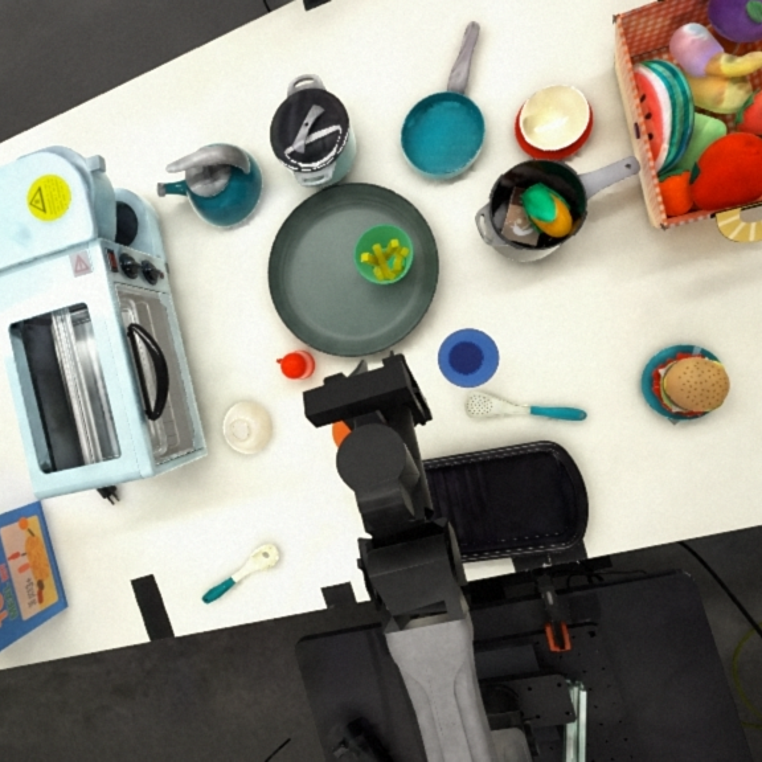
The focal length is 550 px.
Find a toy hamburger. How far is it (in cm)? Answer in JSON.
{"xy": [696, 390], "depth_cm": 66.5}
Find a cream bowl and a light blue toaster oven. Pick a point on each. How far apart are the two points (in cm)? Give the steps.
Cream bowl: pixel (547, 123), depth ~ 74.8 cm
Light blue toaster oven: pixel (29, 224), depth ~ 71.9 cm
Difference across the image ~ 70.5 cm
Depth difference = 74.8 - 71.9 = 2.9 cm
Distance = sqrt(difference across the image**2 + depth difference**2) = sqrt(70.5**2 + 2.9**2) = 70.6 cm
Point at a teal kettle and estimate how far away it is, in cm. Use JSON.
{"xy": [232, 211], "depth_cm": 82.4}
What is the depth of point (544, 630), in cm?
80.6
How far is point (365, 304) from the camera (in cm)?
81.9
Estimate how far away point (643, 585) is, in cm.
77.6
